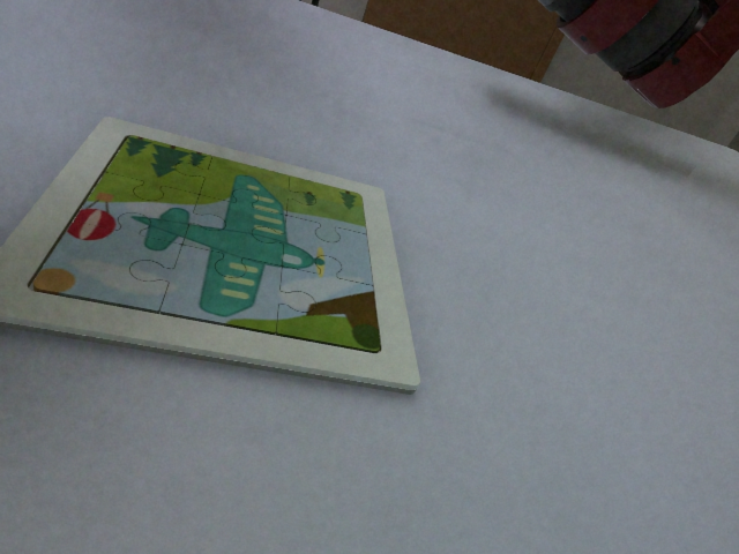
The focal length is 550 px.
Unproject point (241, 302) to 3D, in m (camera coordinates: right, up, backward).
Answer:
(-0.034, -0.007, -0.145)

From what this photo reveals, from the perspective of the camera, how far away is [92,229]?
14.8 cm

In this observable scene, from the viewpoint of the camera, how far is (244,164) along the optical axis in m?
0.203

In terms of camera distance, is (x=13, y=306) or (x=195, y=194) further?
(x=195, y=194)

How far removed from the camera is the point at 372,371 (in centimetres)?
14.1

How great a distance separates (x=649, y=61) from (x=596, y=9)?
53 millimetres

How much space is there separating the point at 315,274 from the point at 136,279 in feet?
0.164

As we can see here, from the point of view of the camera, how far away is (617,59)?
0.362 metres

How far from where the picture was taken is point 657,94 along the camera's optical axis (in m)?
0.369

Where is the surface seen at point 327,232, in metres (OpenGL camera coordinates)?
(-0.014, 0.015, -0.185)

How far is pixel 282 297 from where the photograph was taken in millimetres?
152

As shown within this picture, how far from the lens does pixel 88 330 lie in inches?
4.82

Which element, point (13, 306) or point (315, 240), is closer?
point (13, 306)

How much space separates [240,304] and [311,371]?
0.027m

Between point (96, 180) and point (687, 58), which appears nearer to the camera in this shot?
point (96, 180)

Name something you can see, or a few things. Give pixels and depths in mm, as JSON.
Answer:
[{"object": "jigsaw puzzle board", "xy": [17, 263], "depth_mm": 131}]

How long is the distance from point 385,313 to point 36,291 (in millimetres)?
89

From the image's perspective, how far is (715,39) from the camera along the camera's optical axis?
1.120 feet
